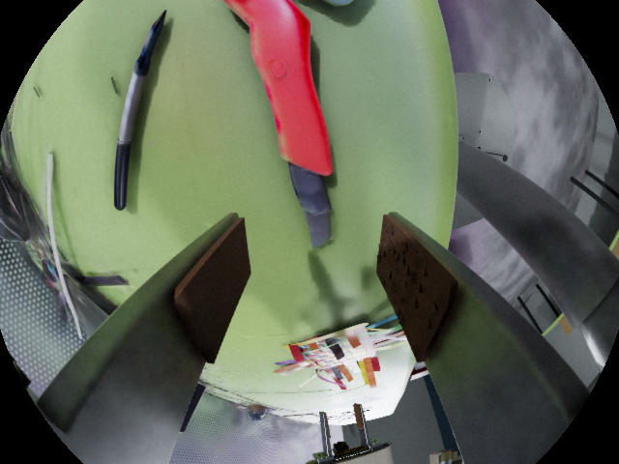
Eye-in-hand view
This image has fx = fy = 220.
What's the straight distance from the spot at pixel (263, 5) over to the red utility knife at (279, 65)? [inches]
1.5 inches.
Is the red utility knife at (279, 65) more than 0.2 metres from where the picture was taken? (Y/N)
N.
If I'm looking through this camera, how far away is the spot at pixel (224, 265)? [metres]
0.060 metres.
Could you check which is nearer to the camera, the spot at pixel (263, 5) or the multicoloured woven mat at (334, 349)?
The spot at pixel (263, 5).
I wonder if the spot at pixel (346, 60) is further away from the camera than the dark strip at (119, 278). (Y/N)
N.
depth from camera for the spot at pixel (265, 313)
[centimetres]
24.9 centimetres.
